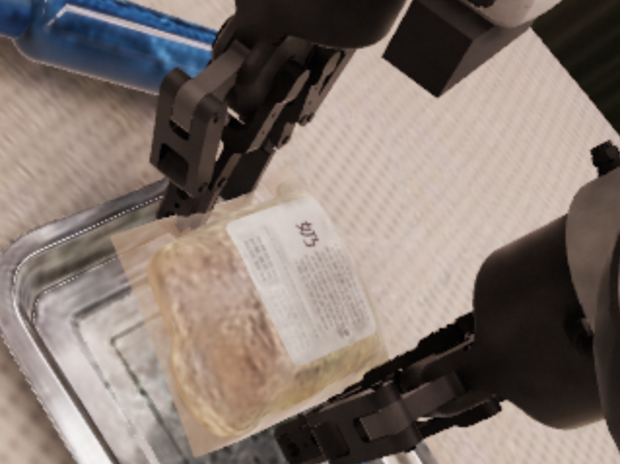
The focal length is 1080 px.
range to the blue spray bottle at x=53, y=20 = 50 cm
est. distance the blue spray bottle at x=53, y=20 to the packaged food at x=284, y=336 = 18 cm
the surface at x=276, y=99 camera range = 45 cm
camera depth of the packaged food at x=284, y=336 = 46 cm
measured depth of the surface at x=173, y=437 = 48 cm
